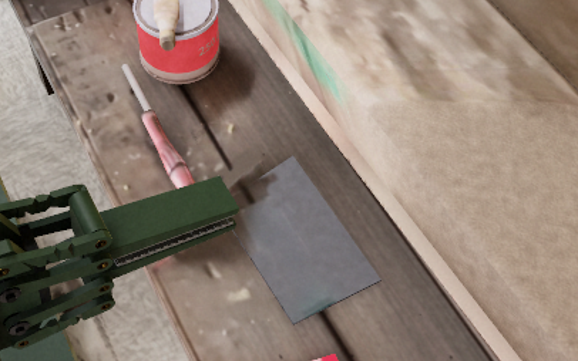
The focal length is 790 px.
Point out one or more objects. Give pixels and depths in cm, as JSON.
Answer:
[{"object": "dark gray sheet", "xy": [271, 209], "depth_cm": 67.2}, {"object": "pink handled screwdriver", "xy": [175, 174], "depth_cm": 67.0}]

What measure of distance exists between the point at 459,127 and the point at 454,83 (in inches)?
1.45

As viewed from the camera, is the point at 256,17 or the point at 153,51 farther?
the point at 153,51

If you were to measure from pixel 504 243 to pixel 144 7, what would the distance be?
0.408m

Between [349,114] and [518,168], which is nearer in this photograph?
[518,168]

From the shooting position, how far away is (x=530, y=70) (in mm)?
537

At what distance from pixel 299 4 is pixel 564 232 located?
22.5 cm

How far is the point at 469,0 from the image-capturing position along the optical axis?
1.873 feet

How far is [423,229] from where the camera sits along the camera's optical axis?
19.41 inches

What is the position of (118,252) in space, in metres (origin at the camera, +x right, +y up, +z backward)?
(-0.084, -0.035, -0.385)

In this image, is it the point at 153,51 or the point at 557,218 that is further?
the point at 153,51

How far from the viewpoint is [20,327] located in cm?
38.0

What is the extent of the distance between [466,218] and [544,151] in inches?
3.03

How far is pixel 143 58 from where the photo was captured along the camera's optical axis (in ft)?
2.448

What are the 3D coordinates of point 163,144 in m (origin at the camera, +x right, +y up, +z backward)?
(-0.110, 0.032, -0.688)

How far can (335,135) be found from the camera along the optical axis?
53.4 centimetres

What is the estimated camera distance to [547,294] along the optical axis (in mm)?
434

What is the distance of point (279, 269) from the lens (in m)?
0.642
